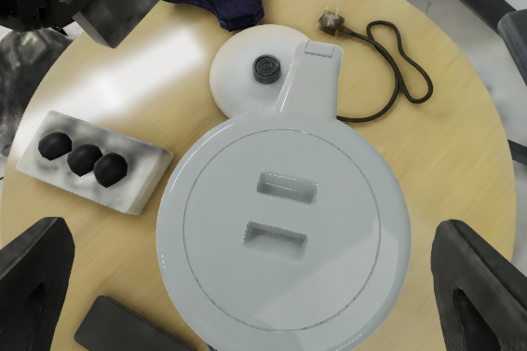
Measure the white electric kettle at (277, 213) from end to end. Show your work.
Actual size: about 12.9 cm
Edge pixels: (226, 120), (353, 350)
Size in pixels = sqrt((353 - 226)^2 + (350 - 120)^2) = 263 px
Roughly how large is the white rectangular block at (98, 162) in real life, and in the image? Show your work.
Actual size: about 16.0 cm
Edge pixels: (32, 136), (156, 185)
Size in pixels = sqrt((156 - 32)^2 + (185 - 136)^2) = 133 px
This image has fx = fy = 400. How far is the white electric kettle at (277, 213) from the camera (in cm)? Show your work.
Distance from the camera = focal length * actual size / size in pixels = 400 * 12.9 / 263 = 19.6 cm
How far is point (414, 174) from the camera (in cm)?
44.3
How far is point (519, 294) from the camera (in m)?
0.07
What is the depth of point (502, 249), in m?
0.41
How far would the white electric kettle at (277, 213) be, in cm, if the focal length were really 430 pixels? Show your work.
Distance from the camera = focal length * actual size / size in pixels = 430 * 12.9 / 263 = 21.1 cm
